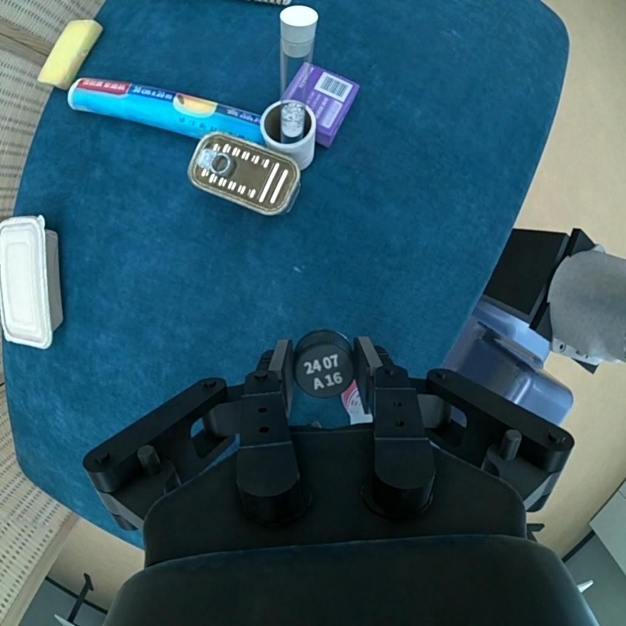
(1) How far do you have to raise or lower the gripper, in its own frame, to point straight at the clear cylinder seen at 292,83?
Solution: 165 mm up
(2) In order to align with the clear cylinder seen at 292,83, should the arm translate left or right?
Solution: left
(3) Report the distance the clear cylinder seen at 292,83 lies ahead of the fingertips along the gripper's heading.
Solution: 67 mm
